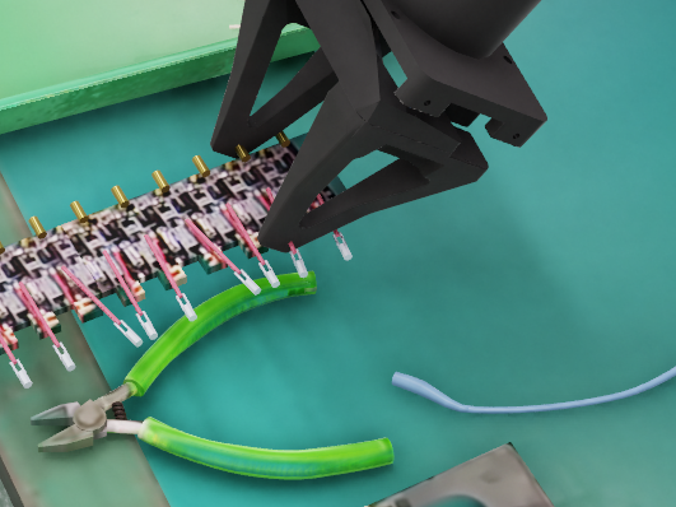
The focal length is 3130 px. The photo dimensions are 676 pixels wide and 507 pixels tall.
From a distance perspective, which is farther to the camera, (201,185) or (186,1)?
(186,1)

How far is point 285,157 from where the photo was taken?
3.678 feet

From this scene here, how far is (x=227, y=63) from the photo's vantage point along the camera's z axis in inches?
47.01

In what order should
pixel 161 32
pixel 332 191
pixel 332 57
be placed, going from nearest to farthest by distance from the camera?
pixel 332 57
pixel 332 191
pixel 161 32

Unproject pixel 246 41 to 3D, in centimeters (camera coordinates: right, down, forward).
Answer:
(-3.2, -7.4, 109.0)

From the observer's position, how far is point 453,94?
1.03 meters

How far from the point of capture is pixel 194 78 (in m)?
1.20

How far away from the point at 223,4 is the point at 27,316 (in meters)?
0.20

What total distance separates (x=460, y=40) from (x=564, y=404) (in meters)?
0.14

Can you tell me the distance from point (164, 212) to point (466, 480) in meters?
0.15

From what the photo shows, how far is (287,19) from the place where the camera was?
1.08 metres

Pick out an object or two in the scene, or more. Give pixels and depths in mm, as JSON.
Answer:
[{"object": "circuit board panel", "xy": [9, 297], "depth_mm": 1077}, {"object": "green handled cutting pliers", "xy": [285, 461], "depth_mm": 1072}]

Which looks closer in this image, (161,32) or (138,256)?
(138,256)

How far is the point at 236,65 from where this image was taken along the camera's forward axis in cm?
109.7

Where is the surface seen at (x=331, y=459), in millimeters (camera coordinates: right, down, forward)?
(-2, 71, 1074)

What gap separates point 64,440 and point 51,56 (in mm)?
185

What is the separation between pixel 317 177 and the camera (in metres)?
1.06

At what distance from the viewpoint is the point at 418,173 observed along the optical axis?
1.08 m
